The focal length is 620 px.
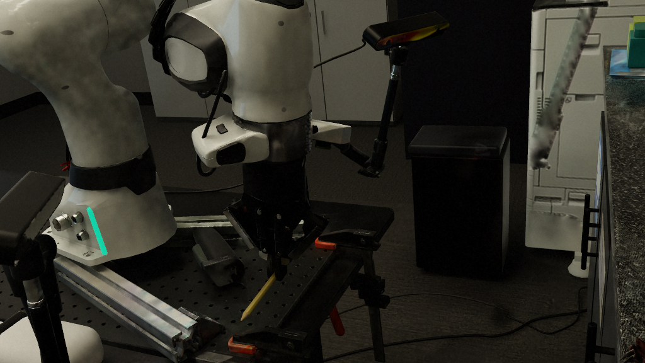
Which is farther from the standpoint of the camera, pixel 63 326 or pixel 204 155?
pixel 63 326

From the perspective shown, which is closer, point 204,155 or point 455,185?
point 204,155

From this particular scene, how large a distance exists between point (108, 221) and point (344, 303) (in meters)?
1.416

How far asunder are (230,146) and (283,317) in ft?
0.941

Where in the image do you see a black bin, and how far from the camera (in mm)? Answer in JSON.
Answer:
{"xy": [468, 208], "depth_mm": 2152}

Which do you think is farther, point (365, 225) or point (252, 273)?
point (365, 225)

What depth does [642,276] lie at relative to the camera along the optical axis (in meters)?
0.676

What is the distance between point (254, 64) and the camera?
24.50 inches

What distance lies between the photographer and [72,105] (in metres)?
0.837

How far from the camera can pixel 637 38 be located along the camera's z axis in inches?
55.48

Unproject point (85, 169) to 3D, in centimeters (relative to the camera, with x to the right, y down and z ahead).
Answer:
(-33.4, -1.7, 88.3)

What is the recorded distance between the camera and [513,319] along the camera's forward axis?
2023 millimetres

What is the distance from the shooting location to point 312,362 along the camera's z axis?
40.38 inches

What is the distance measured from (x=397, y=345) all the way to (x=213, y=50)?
1.522m

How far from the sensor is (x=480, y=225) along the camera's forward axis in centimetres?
216.0

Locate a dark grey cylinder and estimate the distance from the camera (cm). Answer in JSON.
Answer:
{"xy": [220, 261], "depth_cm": 89.4}

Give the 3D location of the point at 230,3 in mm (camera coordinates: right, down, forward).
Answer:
(-91, -176, 619)

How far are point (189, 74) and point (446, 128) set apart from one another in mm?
1693

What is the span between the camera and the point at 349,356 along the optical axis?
1944mm

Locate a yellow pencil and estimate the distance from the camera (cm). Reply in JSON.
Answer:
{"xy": [272, 278], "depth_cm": 78.2}
